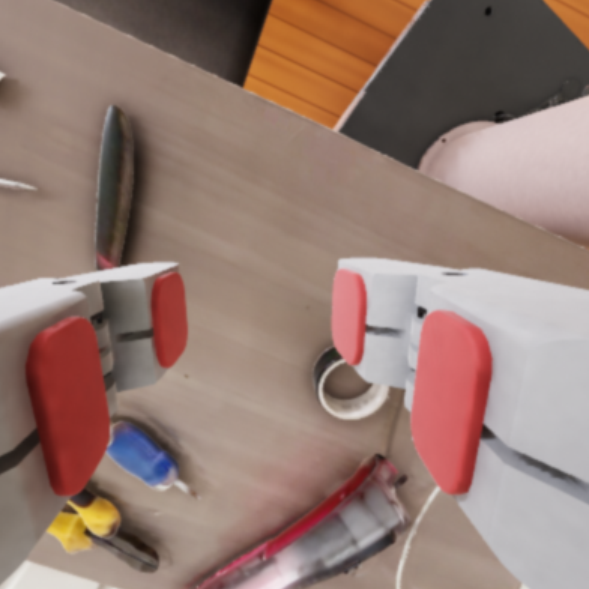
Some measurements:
Find which of the blue cylinder seen at [134, 459] and the spot at pixel [501, 23] lies farther from the camera. spot at pixel [501, 23]
When you look at this photo, can you tell me which of the two, the tape roll seen at [374, 398] or the spot at pixel [450, 179], is positioned farther away from the camera that took it? spot at pixel [450, 179]
Find the depth of the spot at pixel [21, 84]. (in mm) Leave out the unit. 180
nearer the camera? the spot at pixel [412, 534] or the spot at pixel [236, 75] spot at pixel [412, 534]
